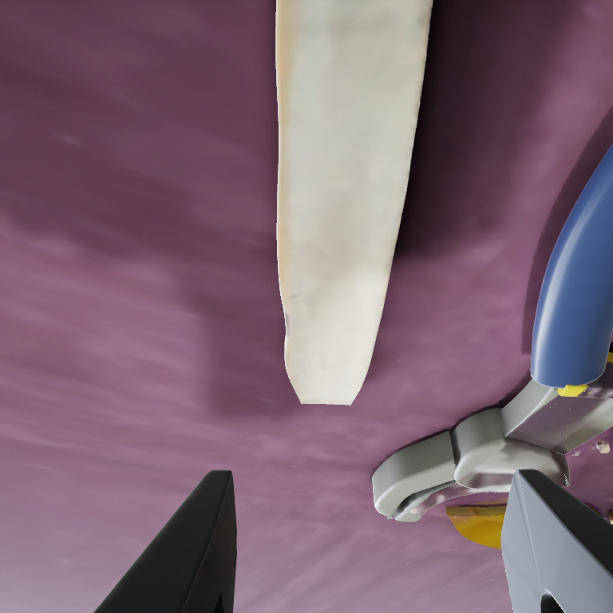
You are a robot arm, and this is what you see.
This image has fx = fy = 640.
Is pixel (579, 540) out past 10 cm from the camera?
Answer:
Nope
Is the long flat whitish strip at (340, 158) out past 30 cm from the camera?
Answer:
Nope
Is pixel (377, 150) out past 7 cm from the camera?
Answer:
Yep
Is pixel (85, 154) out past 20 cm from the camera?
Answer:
Nope
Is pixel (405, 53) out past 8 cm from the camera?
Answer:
Yep
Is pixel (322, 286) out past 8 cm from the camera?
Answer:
Yep
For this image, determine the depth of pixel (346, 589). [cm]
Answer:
33.2
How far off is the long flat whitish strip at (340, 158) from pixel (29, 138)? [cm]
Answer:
6.2
